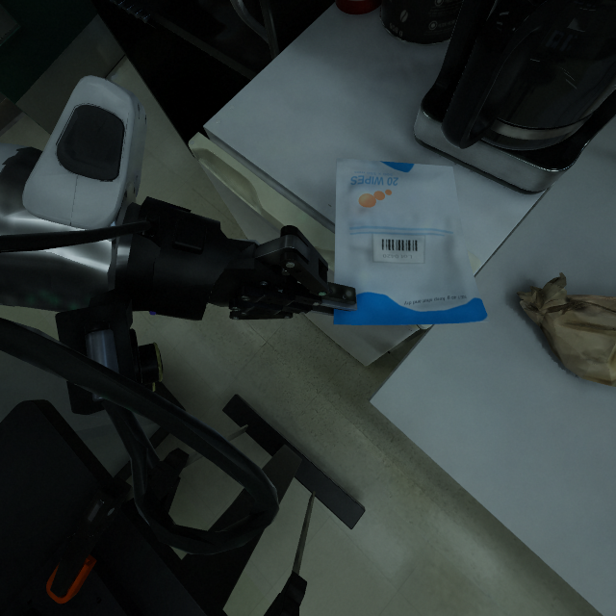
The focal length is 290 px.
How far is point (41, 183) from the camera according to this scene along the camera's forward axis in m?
0.131

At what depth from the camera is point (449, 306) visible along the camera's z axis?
25.5 centimetres

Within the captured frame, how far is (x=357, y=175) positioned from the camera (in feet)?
1.034

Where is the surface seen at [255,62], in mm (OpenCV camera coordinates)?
(-124, -580, 684)

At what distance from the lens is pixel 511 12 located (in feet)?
0.727

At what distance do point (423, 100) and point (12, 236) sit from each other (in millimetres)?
466

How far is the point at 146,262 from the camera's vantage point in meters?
0.160

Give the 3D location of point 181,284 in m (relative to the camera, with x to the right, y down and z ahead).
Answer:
(-0.074, -0.014, 0.171)

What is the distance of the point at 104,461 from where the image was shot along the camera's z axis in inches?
36.79

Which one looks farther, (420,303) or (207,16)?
(207,16)

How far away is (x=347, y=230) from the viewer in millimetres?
290

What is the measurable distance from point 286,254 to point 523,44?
305 millimetres

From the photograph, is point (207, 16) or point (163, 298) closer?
point (163, 298)

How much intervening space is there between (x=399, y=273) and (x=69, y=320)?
0.796ft

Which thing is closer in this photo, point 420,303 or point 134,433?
point 134,433

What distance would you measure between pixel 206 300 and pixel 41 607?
0.359 metres

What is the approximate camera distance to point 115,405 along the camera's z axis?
0.300 ft
